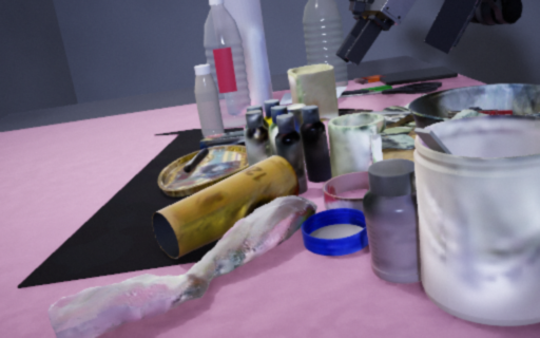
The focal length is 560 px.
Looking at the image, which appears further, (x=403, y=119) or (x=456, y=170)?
(x=403, y=119)

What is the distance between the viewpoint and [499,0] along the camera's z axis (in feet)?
3.838

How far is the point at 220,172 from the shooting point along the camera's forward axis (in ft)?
2.613

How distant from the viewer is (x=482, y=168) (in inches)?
14.17

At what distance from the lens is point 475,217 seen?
0.372 metres

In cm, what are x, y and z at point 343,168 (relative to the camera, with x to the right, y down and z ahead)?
(9.0, -0.1, 69.5)

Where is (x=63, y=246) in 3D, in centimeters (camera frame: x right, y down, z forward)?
(-23.0, 8.7, 63.1)

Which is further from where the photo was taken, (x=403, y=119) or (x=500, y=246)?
(x=403, y=119)

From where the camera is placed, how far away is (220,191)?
22.75 inches

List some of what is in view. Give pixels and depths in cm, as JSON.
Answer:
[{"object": "white plastic bag", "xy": [258, 228], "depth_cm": 53.3}, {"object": "blue jar lid", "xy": [330, 227], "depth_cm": 58.0}]

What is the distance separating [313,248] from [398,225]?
11.4 centimetres

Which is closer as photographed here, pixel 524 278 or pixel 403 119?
pixel 524 278

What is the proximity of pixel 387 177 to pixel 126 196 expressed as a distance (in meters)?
0.436

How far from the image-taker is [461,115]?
1.922 ft

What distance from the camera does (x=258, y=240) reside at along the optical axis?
1.713 ft

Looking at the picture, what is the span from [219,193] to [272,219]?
66mm

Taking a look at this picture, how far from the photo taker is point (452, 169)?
1.223 feet

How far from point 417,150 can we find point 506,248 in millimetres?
89
